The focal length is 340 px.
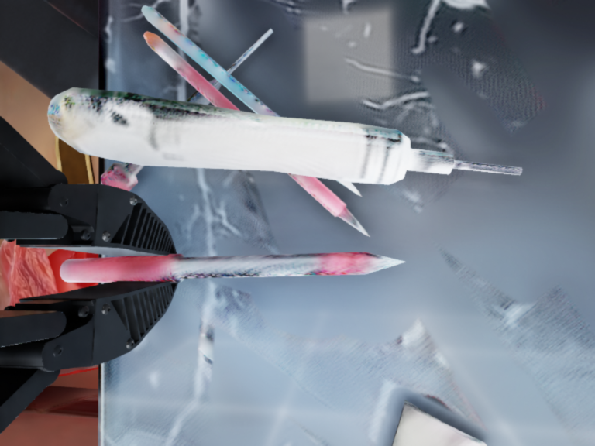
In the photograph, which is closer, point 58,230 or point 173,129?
point 58,230

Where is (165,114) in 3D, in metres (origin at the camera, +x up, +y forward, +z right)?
(0.048, 0.150, -0.058)

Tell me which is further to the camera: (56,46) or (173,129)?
(56,46)

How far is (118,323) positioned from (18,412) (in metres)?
0.040

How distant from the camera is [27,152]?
0.094m

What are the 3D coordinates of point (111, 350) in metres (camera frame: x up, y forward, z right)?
(-0.046, 0.122, -0.067)

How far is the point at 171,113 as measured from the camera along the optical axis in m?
0.150

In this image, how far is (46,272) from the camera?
642 mm

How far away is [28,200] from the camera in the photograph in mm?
99

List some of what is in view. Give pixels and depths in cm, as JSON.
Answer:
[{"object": "electric screwdriver", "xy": [167, 135], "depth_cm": 15.1}]

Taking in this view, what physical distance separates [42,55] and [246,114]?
707 mm

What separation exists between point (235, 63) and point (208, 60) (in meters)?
0.015

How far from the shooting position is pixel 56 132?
0.532 ft

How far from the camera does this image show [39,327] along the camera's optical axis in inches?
3.65

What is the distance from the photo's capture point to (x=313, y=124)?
149mm

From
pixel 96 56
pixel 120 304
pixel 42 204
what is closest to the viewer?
pixel 42 204

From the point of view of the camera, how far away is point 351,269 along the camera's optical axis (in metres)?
0.148

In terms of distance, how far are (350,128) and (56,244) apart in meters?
0.117
